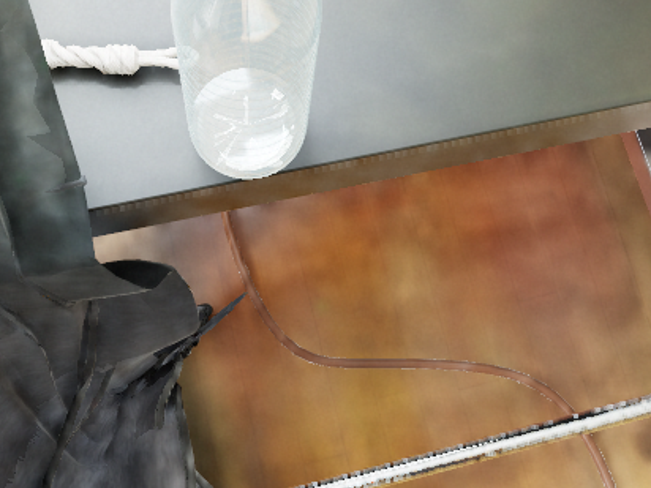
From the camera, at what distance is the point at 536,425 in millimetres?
863

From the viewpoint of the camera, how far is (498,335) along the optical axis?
985mm

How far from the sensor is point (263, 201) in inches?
22.67

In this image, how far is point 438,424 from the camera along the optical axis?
95.9 cm

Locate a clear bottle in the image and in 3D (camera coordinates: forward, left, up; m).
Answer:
(259, 89), at (0.412, 0.026, 0.062)

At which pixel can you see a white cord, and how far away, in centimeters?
(108, 60), 52.9 centimeters

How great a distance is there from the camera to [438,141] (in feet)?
1.789

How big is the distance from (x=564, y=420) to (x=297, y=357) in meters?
0.248

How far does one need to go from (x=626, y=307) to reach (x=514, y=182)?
160mm

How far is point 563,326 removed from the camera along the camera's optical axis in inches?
39.04

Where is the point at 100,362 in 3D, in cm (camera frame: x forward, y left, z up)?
(74.0, 16.2, -8.5)

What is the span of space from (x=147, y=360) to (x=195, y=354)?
0.299 feet

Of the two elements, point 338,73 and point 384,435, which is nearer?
point 338,73

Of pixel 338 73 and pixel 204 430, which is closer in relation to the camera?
pixel 338 73

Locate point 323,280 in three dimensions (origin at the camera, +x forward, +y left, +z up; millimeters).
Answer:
(987, 2, -35)

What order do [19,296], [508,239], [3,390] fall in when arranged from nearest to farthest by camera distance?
1. [19,296]
2. [3,390]
3. [508,239]

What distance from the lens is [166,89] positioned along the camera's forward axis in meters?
0.543

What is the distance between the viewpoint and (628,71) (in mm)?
563

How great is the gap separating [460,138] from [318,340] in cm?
45.6
